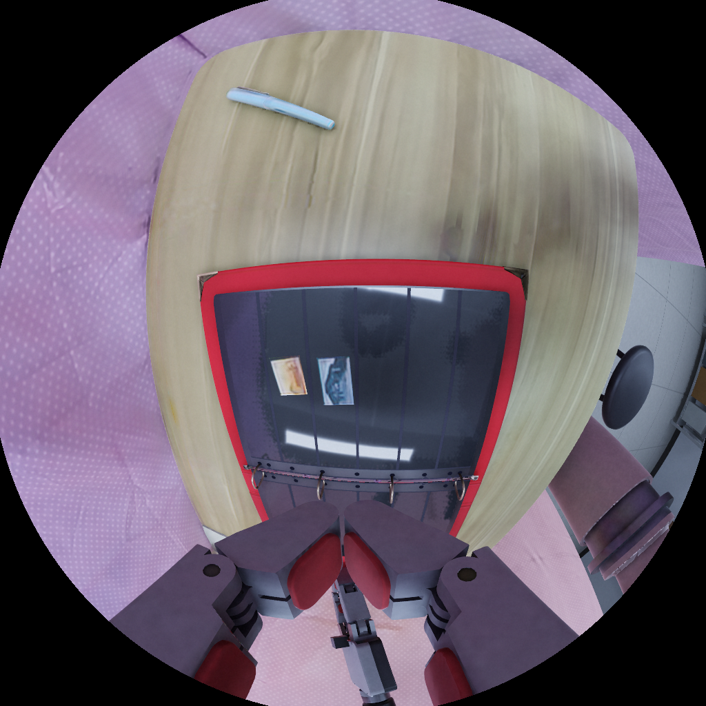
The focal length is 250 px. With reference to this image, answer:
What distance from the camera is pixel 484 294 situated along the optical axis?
190 millimetres

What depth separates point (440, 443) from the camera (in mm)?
239

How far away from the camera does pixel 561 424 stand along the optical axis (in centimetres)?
22.8

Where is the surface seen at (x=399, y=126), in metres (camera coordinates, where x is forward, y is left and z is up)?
(0.154, -0.041, 0.200)

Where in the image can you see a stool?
(624, 407)

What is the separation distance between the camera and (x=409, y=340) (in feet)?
0.690

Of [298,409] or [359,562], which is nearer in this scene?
[359,562]

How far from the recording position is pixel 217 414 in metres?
0.271

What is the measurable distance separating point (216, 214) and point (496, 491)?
47.7 centimetres

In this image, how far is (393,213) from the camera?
0.183 meters

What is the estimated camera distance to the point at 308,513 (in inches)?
3.42

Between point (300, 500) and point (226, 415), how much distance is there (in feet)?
0.492

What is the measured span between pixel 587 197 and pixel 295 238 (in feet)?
1.018

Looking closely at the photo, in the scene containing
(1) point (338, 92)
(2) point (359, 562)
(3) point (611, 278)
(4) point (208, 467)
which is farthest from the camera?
(4) point (208, 467)

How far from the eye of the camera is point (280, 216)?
192 mm

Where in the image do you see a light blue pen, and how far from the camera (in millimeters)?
[297,112], 146 millimeters

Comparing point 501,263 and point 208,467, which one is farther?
point 208,467

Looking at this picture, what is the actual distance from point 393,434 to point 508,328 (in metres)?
0.153

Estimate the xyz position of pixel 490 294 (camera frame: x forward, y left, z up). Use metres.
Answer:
(0.189, -0.119, 0.050)
